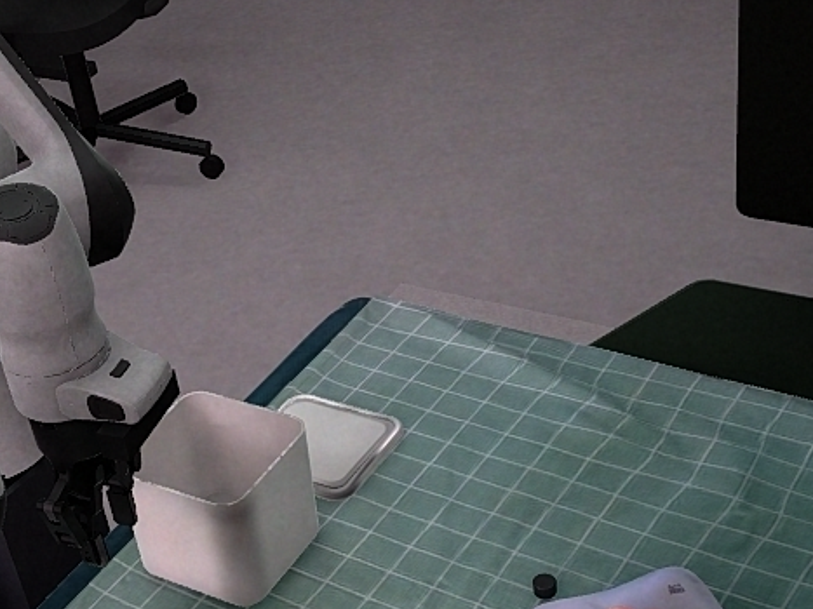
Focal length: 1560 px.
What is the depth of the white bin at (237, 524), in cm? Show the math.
Actual span ≈ 18.9 cm
Opposite edges: (200, 591), (253, 405)
Apparent span = √((253 - 200)² + (591 - 405)²) = 193 px
Depth = focal length · actual span / apparent span = 1560 · 18.9 / 193 = 152.8 cm
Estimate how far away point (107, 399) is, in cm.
121.1
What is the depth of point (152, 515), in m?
1.49
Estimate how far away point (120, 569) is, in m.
1.57
